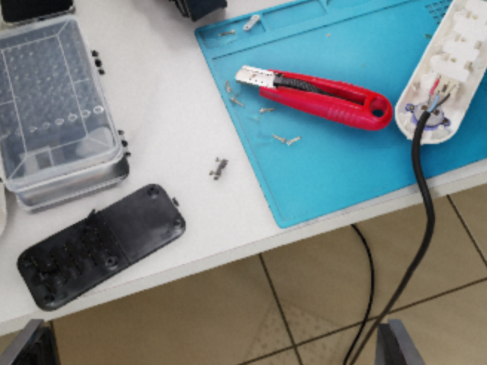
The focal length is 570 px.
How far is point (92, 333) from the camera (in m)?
1.207
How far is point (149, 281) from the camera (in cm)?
45.4
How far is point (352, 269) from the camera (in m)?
1.263
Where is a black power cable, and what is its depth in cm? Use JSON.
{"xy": [420, 126], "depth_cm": 46.7}
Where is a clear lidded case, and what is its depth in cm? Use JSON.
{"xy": [55, 125], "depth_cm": 44.2}
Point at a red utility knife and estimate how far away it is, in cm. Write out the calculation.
Position in the image: (308, 94)
Edge pixels: (239, 70), (391, 117)
Size in pixels = sqrt((391 - 239)**2 + (117 - 70)**2) = 159 px
True size ~ 14.3 cm
Depth = focal length * true size / size in pixels = 570 * 14.3 / 159 = 51.3 cm
